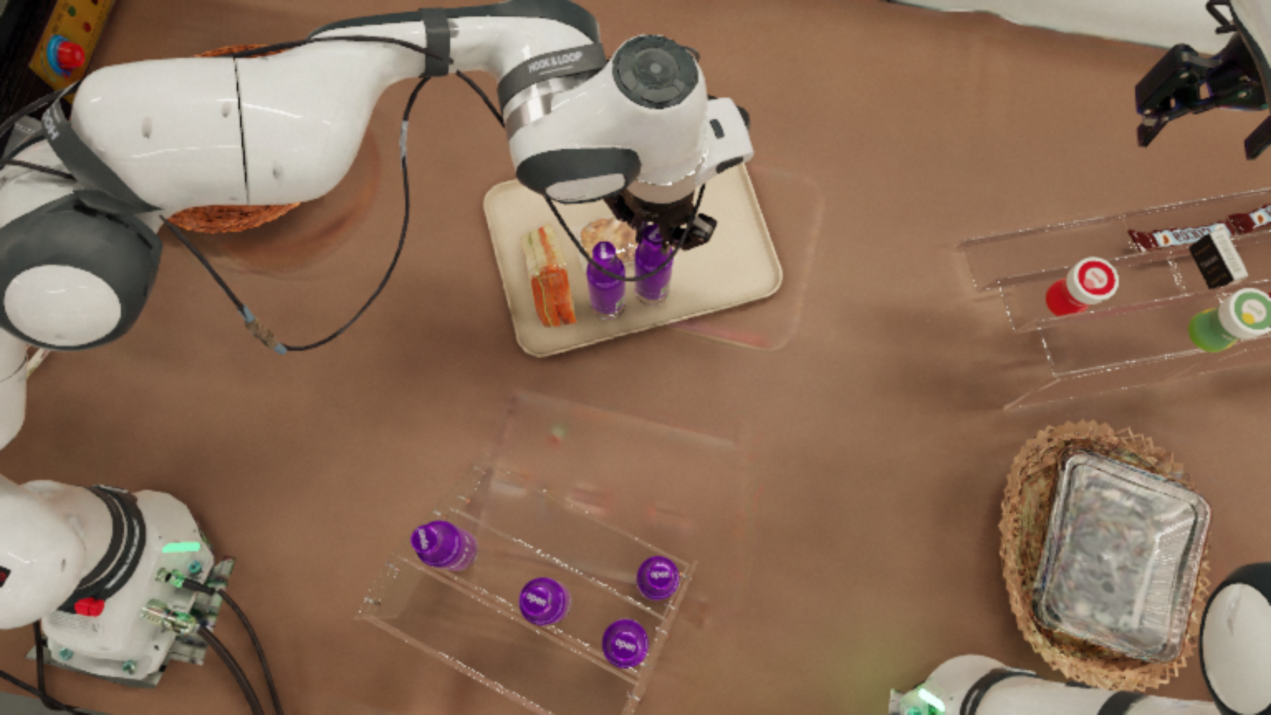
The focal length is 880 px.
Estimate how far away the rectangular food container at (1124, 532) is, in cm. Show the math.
Physical size ≈ 22.0 cm
Opposite edges: (1100, 646), (1138, 468)
Size in pixels = sqrt((1138 - 1100)^2 + (646 - 468)^2) = 182 px
Distance = focal length * physical size / size in pixels = 880 * 22.0 / 182 = 106.4 cm
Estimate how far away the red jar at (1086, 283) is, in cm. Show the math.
Physical size ≈ 9.0 cm
Opposite edges: (1047, 304), (1115, 268)
Size in pixels = sqrt((1115 - 1047)^2 + (304 - 268)^2) = 77 px
Distance = focal length * physical size / size in pixels = 880 * 9.0 / 77 = 102.9 cm
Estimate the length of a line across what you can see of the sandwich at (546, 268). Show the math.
Physical size ≈ 14.4 cm
Opposite edges: (536, 228), (562, 325)
Size in pixels = sqrt((562 - 536)^2 + (325 - 228)^2) = 100 px
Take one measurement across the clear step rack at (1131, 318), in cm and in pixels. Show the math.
Physical size ≈ 24.8 cm
Opposite edges: (1082, 220), (1113, 392)
Size in pixels = sqrt((1113 - 1082)^2 + (392 - 220)^2) = 175 px
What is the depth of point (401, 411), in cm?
118.6
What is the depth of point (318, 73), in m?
0.67
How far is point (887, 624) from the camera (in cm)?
111.5
